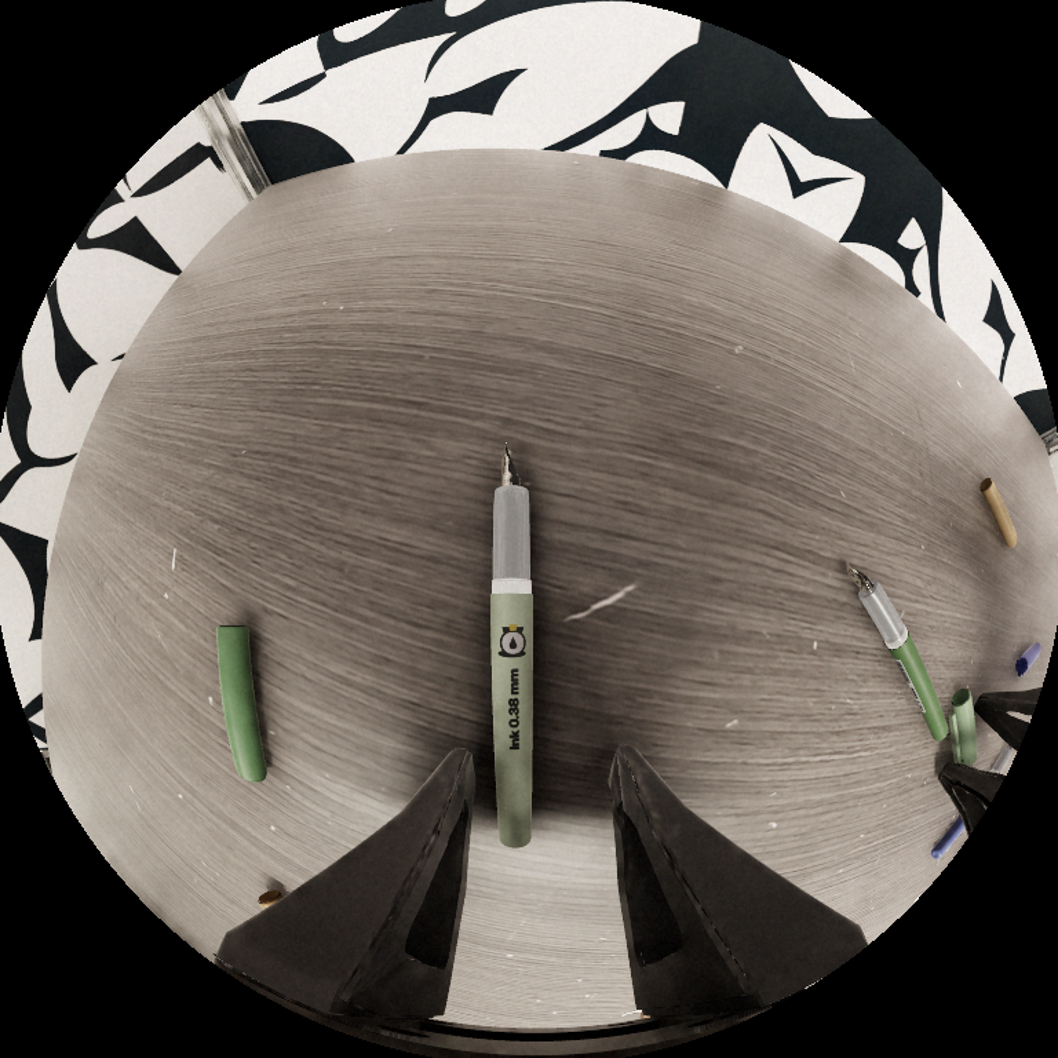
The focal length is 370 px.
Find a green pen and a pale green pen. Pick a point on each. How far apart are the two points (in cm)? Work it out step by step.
Green pen: at (901, 645), depth ≈ 8.8 cm
Pale green pen: at (518, 610), depth ≈ 9.7 cm
Offset in the image plane ≈ 15.2 cm
Depth offset = 9.7 − 8.8 = 0.9 cm
Straight-line distance = √(offset in the image plane² + depth offset²) = √(15.2² + 0.9²) = 15.2 cm
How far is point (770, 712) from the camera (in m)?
0.096
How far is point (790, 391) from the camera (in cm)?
12.5
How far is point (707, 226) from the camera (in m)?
0.157
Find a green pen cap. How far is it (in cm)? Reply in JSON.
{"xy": [240, 722], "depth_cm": 8.8}
